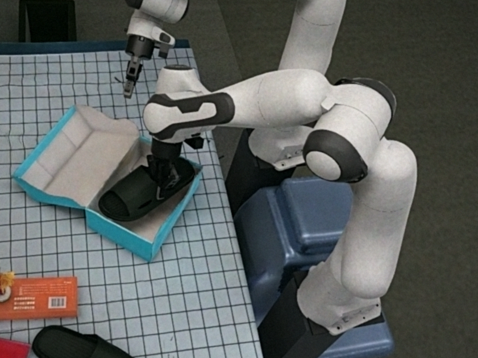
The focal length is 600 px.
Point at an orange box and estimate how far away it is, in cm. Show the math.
Location: (29, 305)
Edges: (28, 277), (30, 319)
Size in pixels = √((30 - 28)² + (319 - 277)²) = 42 px
True size ≈ 9.6 cm
Depth = focal length · true size / size in pixels = 600 · 9.6 / 42 = 137.1 cm
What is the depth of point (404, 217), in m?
1.143
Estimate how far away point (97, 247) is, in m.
1.543
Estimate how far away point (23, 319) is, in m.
1.404
